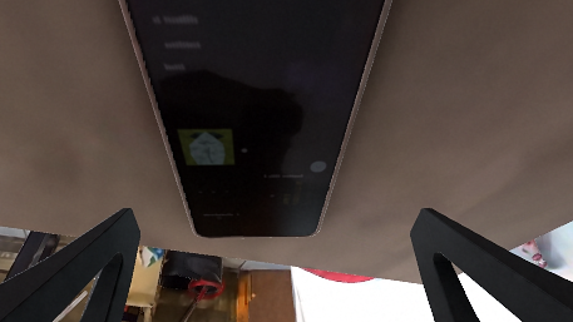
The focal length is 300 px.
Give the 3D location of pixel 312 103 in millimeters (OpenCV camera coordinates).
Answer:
(9, -21, 117)

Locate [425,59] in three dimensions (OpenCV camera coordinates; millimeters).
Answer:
(50, -37, 119)

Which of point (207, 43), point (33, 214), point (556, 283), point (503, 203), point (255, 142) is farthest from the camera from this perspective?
point (503, 203)

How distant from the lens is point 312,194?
15.9 cm

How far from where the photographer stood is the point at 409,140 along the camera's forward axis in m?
0.15

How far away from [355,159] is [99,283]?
0.12m

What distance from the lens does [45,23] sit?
0.10m

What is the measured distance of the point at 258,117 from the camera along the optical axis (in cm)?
11.9

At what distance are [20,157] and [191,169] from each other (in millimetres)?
85

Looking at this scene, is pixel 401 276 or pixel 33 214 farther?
pixel 401 276

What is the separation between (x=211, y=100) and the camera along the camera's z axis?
111mm

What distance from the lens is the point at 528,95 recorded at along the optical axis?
0.14 metres

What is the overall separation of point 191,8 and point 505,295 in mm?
110

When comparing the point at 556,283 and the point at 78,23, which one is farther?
the point at 78,23

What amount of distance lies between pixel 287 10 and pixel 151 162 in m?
0.10

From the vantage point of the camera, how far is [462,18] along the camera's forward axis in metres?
0.11

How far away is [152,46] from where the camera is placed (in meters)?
0.10
